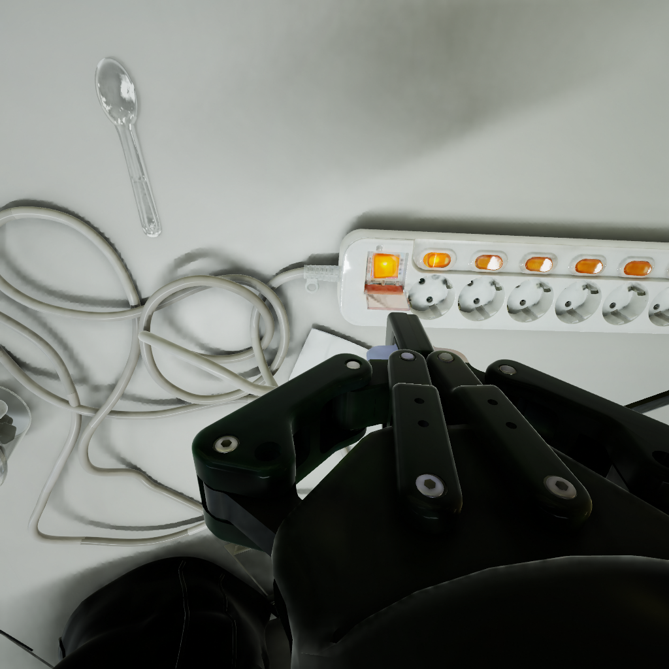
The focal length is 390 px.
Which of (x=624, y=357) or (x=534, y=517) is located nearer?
(x=534, y=517)

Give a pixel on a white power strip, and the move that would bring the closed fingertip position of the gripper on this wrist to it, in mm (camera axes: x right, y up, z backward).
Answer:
(564, 283), offset (158, 40, -144)

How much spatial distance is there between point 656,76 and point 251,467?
1.305 ft

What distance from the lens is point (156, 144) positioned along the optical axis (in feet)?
0.96

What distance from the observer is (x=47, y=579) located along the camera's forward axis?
1.639 feet

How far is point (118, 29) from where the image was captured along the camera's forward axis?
26.2cm

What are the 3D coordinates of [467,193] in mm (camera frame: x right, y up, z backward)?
(109, 115, -320)

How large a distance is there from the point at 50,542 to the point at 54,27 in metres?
0.47

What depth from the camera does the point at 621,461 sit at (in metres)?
0.10

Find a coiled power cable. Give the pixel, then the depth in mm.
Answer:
[145,314], 305 mm

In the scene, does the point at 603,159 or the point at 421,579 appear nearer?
the point at 421,579

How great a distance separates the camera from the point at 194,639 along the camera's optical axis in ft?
1.27

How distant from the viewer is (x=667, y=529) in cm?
7.6

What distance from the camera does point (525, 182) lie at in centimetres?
31.9

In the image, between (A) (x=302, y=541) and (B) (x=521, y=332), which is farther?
(B) (x=521, y=332)

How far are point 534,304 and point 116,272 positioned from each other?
0.36 meters

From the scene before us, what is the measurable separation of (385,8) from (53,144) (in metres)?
0.26

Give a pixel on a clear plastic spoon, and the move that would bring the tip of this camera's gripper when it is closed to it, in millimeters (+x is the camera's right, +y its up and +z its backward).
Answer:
(108, 75), offset (-185, 179, -98)

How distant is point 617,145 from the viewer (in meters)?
0.31

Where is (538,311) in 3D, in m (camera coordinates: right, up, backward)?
(0.174, 0.019, -0.333)
